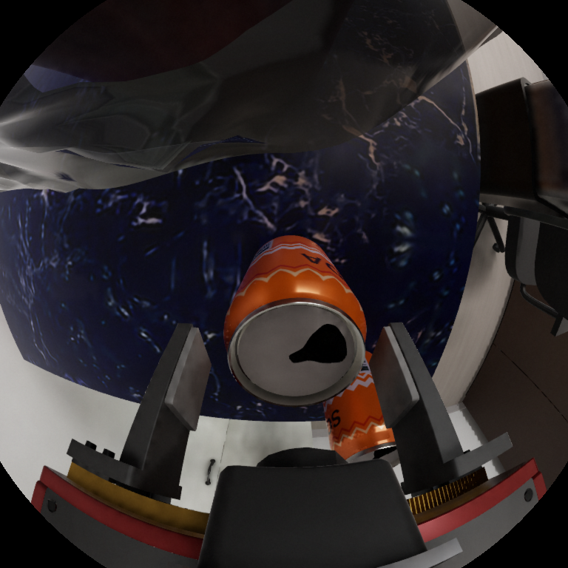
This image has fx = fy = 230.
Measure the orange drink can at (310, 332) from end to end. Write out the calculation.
True size ≈ 5.9 cm
Edges: (235, 294), (364, 359)
Size in pixels = √((364 - 235)² + (359 - 294)²) = 144 px
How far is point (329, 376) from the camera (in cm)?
9.4
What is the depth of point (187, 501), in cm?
56.8
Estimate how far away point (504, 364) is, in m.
0.977
